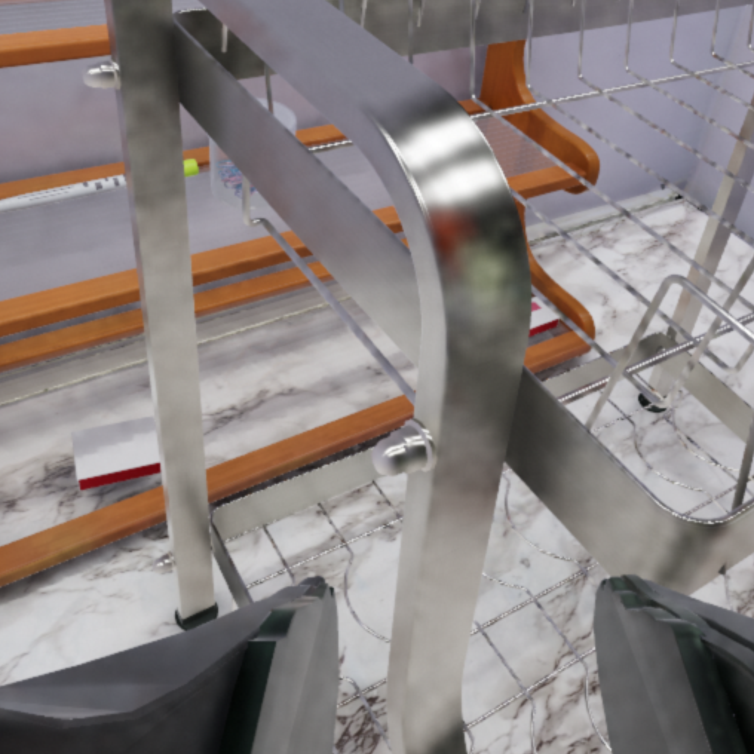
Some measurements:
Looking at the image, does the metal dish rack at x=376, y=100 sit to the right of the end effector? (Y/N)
N

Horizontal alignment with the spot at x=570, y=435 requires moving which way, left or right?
right

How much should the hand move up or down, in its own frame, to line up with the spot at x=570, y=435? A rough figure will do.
down by 1 in

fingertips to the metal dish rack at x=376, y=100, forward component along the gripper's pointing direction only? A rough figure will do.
3 in

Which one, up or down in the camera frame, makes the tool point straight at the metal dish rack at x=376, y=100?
up

